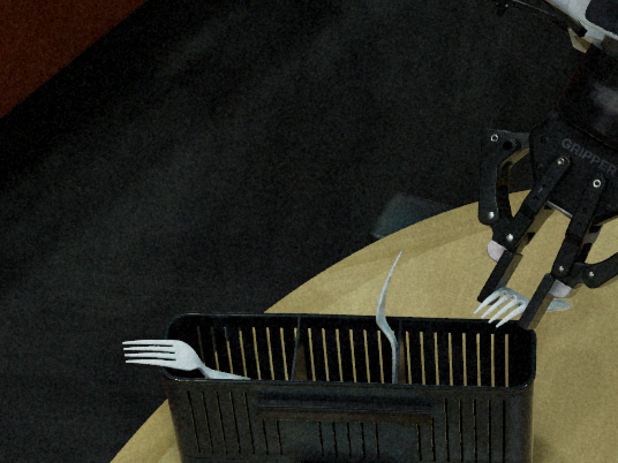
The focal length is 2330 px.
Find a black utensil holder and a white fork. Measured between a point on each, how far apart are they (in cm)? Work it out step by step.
Black utensil holder: at (358, 435), depth ≈ 165.9 cm
White fork: at (381, 304), depth ≈ 163.5 cm
Difference in the image plane ≈ 9.4 cm
Depth difference = 165.9 - 163.5 = 2.4 cm
Distance = sqrt(difference in the image plane^2 + depth difference^2) = sqrt(9.4^2 + 2.4^2) = 9.7 cm
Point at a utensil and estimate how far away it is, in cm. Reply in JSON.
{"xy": [518, 301], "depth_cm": 144.8}
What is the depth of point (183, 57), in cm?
277.8
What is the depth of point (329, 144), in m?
2.66
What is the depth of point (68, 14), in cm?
250.5
